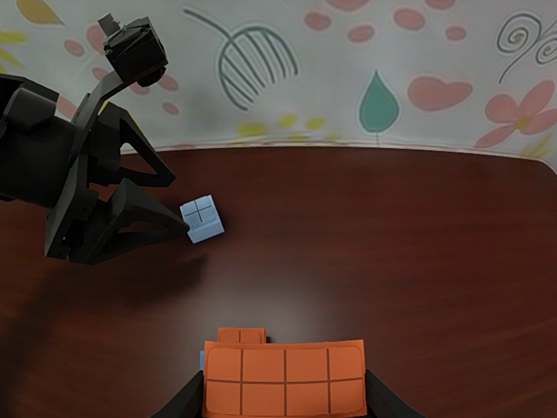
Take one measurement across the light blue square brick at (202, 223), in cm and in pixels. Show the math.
True size ≈ 3.7 cm
Edges: (193, 200), (208, 237)
Size in the image = √((208 − 193)² + (237 − 200)²) = 40 px
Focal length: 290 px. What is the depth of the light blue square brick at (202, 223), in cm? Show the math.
Depth = focal length × true size ÷ size in the image = 290 × 3.7 ÷ 40 = 26.8 cm
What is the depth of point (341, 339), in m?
0.21
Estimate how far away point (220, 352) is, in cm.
9.7
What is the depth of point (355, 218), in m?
0.27
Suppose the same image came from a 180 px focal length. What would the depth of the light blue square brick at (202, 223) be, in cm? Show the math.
Depth = focal length × true size ÷ size in the image = 180 × 3.7 ÷ 40 = 16.6 cm
